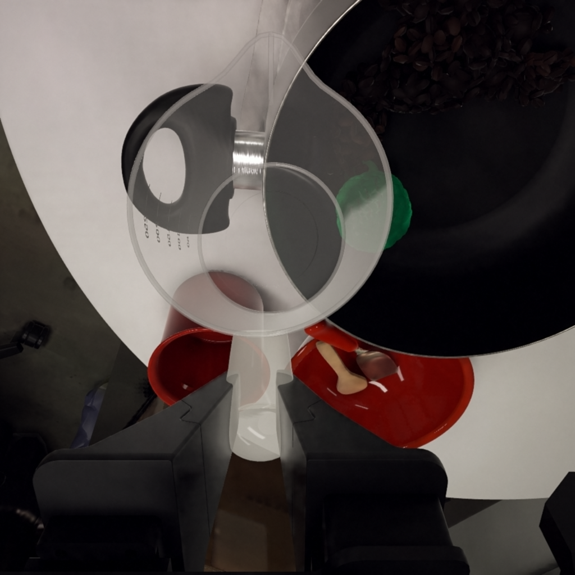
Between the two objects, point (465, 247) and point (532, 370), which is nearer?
point (465, 247)

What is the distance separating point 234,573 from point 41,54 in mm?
356

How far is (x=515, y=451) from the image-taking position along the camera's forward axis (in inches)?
23.71

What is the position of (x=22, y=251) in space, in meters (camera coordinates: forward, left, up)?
(1.252, 0.586, 0.080)

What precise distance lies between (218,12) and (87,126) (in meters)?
0.118

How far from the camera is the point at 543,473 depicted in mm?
625

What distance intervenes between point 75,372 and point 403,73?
4.359 ft

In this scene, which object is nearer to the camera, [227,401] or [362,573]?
[362,573]

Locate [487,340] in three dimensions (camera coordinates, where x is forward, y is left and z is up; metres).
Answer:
(0.379, -0.134, -0.036)

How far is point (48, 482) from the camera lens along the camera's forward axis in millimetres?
115

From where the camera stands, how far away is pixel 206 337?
0.498 meters

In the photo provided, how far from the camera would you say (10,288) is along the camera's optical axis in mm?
1310

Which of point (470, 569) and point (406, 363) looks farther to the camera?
point (470, 569)

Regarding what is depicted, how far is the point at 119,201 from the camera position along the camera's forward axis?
420mm

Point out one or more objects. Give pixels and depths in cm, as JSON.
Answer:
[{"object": "clear measuring cup", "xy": [274, 165], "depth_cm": 25.7}, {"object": "red handled utensil", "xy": [367, 360], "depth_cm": 50.3}]

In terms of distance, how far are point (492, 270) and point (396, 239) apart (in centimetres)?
10.9

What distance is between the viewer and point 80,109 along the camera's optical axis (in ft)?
1.247

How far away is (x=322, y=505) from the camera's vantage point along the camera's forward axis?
118mm
